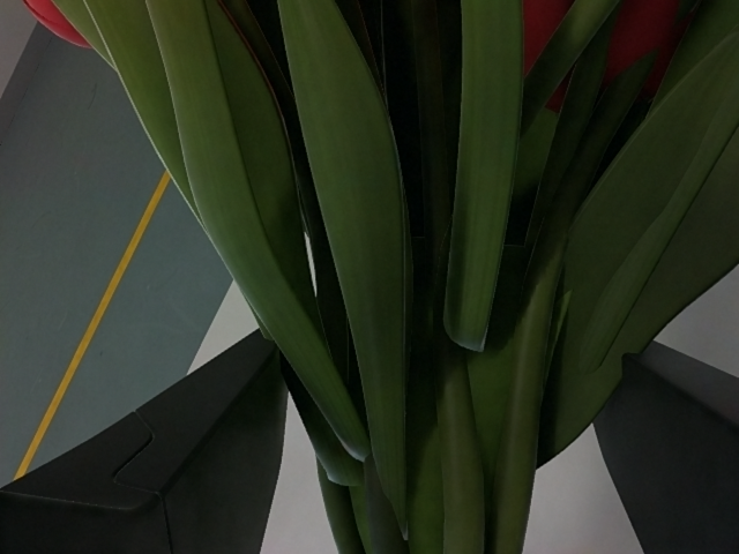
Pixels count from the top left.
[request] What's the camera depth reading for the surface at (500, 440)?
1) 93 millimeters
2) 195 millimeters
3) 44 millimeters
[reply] 1
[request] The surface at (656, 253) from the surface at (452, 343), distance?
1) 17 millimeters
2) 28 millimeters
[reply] 2
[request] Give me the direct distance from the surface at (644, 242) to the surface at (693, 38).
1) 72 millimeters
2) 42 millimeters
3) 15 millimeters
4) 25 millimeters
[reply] 4
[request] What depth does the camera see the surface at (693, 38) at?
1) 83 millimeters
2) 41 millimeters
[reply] 1
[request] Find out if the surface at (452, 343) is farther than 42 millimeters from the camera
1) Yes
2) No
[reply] 1
